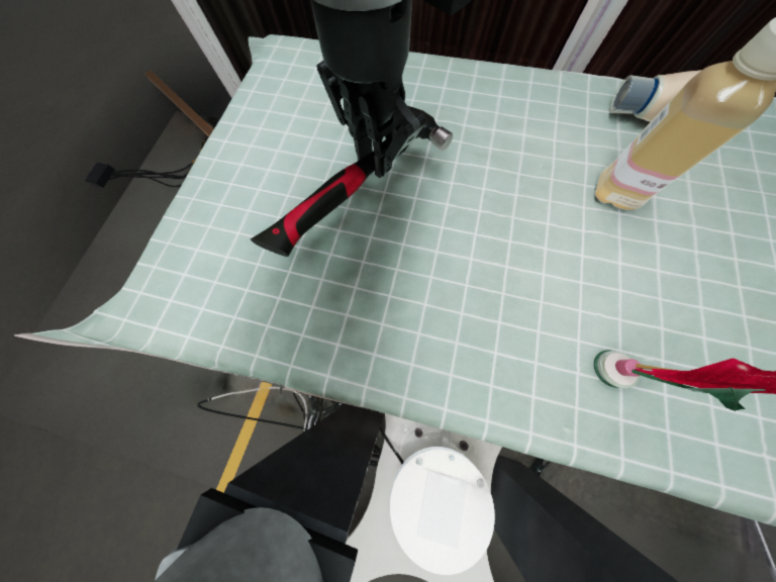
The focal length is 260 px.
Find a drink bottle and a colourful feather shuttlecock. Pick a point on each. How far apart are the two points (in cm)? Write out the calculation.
Drink bottle: pixel (692, 129), depth ≈ 25.0 cm
Colourful feather shuttlecock: pixel (741, 374), depth ≈ 19.5 cm
Gap in the image plane ≈ 22.3 cm
Depth gap = 25.0 − 19.5 = 5.5 cm
Distance = √(gap in the image plane² + depth gap²) = √(22.3² + 5.5²) = 23.0 cm
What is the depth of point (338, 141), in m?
0.411
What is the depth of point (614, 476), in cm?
27.0
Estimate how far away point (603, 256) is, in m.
0.338
